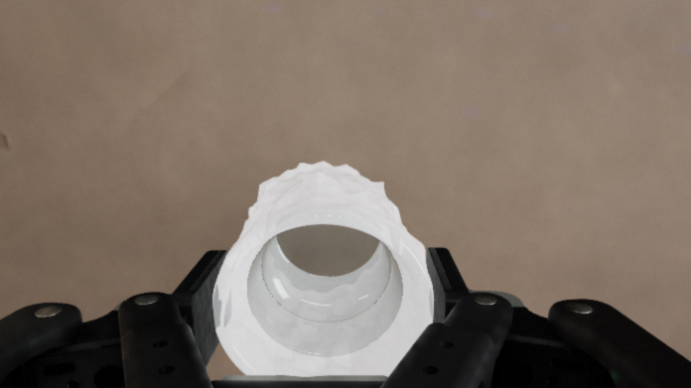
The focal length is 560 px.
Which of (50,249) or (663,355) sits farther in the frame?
(50,249)

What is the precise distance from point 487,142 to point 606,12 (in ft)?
0.23

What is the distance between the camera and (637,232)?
25.5 centimetres

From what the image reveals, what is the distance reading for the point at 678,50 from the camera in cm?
22.6

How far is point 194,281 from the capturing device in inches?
5.47

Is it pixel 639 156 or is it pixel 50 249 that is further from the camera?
pixel 50 249

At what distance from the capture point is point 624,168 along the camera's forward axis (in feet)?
0.81

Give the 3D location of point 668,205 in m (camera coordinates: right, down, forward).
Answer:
(0.146, 0.005, 0.248)

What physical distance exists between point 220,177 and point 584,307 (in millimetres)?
215

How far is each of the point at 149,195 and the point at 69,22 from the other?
95mm

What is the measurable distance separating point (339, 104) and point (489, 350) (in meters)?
0.18

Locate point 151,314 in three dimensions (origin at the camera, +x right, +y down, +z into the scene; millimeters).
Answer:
(-40, 25, 115)

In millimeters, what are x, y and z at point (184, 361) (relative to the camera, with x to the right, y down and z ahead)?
(-25, 26, 88)

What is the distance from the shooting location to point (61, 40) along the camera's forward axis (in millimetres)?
284

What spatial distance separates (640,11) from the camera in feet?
0.73

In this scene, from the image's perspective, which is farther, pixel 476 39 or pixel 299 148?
pixel 299 148

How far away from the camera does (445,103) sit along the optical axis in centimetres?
25.4

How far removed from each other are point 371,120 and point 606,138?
0.10 metres

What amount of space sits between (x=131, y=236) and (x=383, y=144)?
15.6 centimetres

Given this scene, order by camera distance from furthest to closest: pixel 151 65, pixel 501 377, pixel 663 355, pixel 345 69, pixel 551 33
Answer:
pixel 151 65 > pixel 345 69 > pixel 551 33 > pixel 501 377 > pixel 663 355

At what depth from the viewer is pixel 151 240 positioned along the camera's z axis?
316 millimetres

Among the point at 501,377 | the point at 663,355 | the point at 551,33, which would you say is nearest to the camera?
the point at 663,355

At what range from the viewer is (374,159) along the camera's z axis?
0.27 meters
